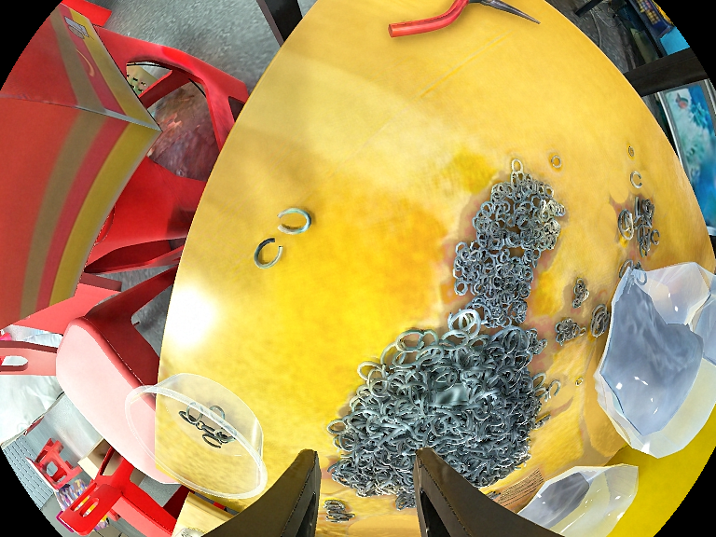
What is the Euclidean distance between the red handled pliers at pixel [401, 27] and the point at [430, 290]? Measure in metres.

approx. 0.154 metres

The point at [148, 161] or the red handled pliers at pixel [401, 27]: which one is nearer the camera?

the red handled pliers at pixel [401, 27]

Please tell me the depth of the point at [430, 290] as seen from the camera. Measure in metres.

approx. 0.154 metres

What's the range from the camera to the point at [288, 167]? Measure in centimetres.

approx. 13.8 centimetres

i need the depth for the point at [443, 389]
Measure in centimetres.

approx. 15.7 centimetres

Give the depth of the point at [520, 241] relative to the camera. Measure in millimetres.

approx. 142 millimetres

